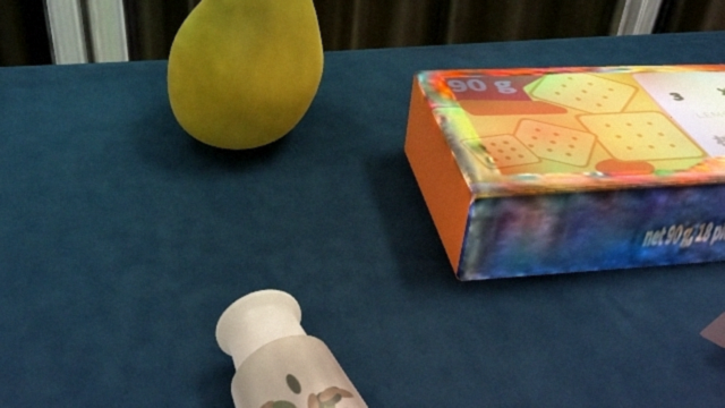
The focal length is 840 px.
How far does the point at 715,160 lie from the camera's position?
0.344 m

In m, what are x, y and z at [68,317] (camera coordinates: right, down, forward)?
(-0.107, 0.041, 0.308)

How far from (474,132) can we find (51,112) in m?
0.212

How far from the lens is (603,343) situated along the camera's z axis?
1.045 ft

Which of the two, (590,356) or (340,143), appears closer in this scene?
(590,356)

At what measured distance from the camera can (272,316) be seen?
274mm

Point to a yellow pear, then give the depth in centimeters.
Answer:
(265,56), 36.4 centimeters

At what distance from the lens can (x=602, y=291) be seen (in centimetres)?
34.2

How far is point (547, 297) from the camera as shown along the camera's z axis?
1.105ft

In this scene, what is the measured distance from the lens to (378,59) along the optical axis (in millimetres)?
490

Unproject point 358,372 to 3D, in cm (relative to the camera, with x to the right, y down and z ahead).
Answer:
(-0.1, 5.9, 29.8)

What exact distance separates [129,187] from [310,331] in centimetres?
11.7

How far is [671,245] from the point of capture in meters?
0.350

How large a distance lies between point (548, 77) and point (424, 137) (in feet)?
0.221

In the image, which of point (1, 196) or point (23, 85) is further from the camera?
point (23, 85)

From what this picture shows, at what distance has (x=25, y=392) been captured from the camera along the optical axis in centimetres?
27.9

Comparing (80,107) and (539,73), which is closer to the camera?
(539,73)

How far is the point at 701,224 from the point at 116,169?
25.5cm
